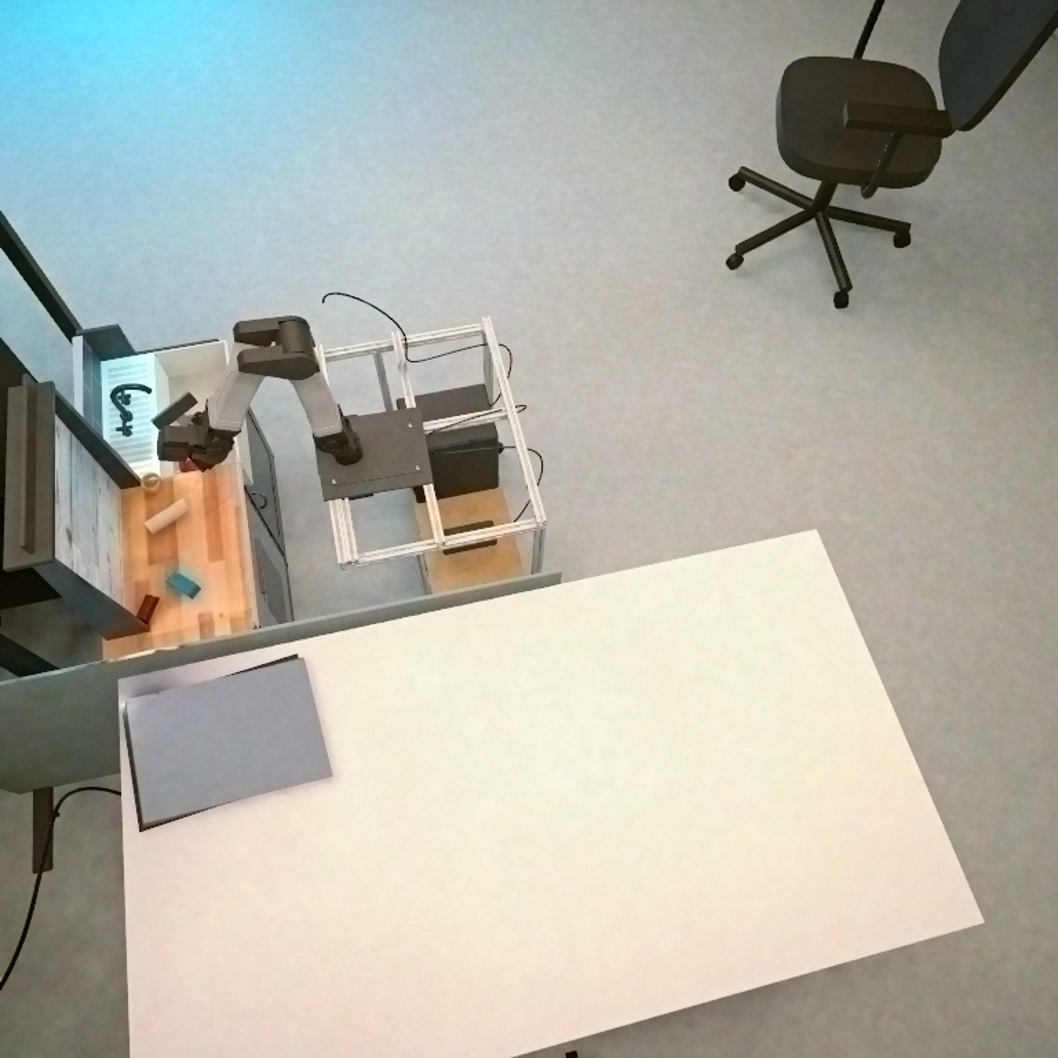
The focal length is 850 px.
Quick check: width of the laptop? Measure in m.
=> 0.21
Actual length of the laptop, please. Measure in m.
=> 0.31
How far is the laptop from where the picture was taken? Measure in m.
=> 1.41
